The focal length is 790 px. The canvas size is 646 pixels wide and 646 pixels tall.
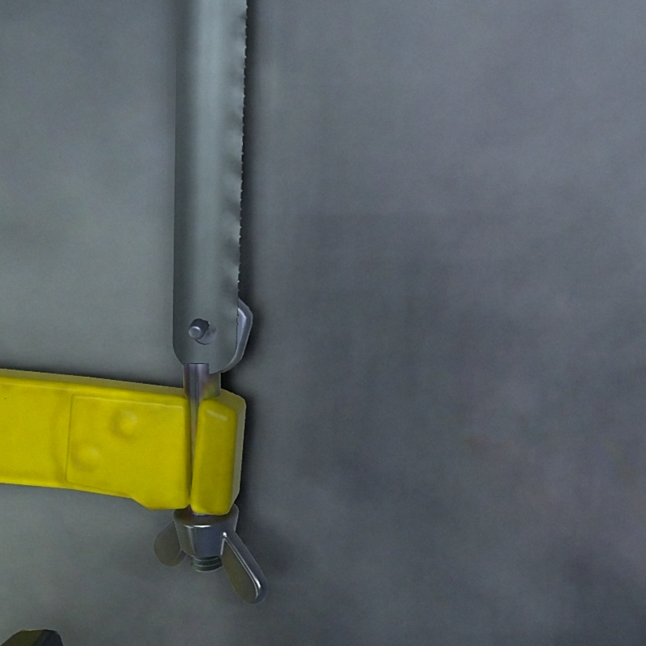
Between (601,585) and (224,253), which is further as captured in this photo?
(601,585)

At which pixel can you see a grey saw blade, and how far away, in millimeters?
[213,172], 121 millimeters

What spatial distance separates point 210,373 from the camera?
0.13 meters

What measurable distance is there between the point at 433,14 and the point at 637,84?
0.114ft

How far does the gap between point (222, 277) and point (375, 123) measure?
0.04 meters

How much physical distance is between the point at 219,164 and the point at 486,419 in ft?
0.21

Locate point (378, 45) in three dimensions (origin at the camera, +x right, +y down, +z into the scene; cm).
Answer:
(0.9, -4.5, 12.7)

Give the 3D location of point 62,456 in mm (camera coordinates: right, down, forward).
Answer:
(-43, 22, 132)

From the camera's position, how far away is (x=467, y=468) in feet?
0.46

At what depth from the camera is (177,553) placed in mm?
139

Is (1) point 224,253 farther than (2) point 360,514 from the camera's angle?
No

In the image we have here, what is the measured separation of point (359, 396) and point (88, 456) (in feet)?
0.15

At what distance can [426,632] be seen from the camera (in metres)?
0.15

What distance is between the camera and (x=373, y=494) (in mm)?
144

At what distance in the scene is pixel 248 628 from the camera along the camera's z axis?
0.496 feet

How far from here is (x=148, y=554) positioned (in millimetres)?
149

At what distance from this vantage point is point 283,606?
5.90 inches
